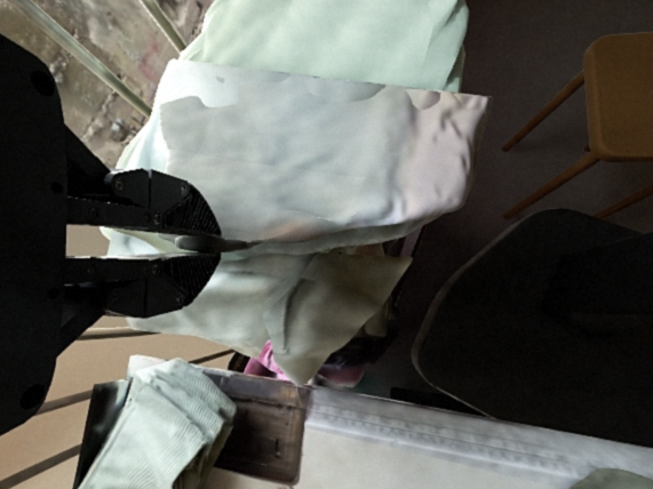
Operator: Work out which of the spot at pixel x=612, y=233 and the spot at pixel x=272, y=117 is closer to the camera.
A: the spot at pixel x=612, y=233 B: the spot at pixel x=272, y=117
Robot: B
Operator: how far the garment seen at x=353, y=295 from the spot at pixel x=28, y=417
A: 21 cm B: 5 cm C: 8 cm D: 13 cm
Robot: A
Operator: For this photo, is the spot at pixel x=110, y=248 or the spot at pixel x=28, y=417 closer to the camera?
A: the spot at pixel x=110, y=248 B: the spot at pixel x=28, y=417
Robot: B
